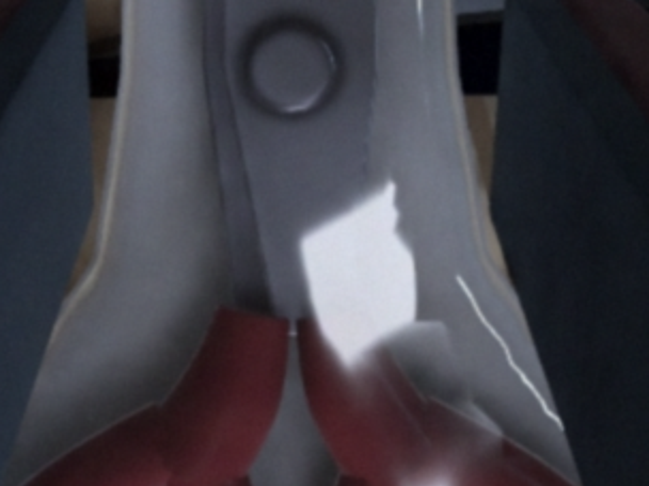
Does the spot at (586, 244) appear deeper in the image than the spot at (86, 167)? Format: JSON -> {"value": false}
Judging from the image, how far is the spot at (22, 254) from the spot at (594, 156)? Answer in mm. Format: JSON -> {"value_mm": 34}
Depth of the spot at (628, 303) from the viewer? Answer in mm. Format: JSON -> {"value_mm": 68}
How much is the distance from the spot at (39, 348) to the spot at (628, 303)? Answer in mm. Format: JSON -> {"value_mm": 39}
What is the distance between the camera and the spot at (39, 348)? Answer in mm. Format: JSON -> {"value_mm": 88}
